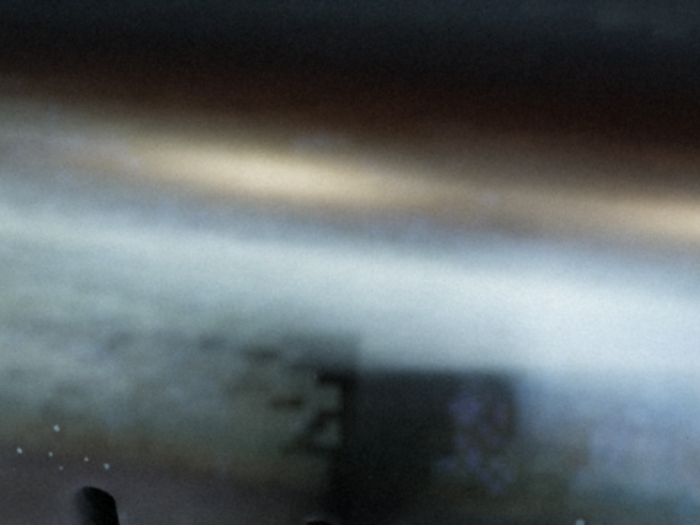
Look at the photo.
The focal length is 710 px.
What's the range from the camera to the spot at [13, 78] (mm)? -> 86 mm, roughly.
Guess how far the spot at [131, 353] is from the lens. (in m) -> About 0.089 m from the camera.
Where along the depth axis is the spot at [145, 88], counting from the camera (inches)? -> I'd say 3.4 in.
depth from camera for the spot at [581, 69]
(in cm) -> Roughly 8.8 cm from the viewpoint.
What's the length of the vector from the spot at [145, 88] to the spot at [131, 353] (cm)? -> Looks like 3.3 cm.
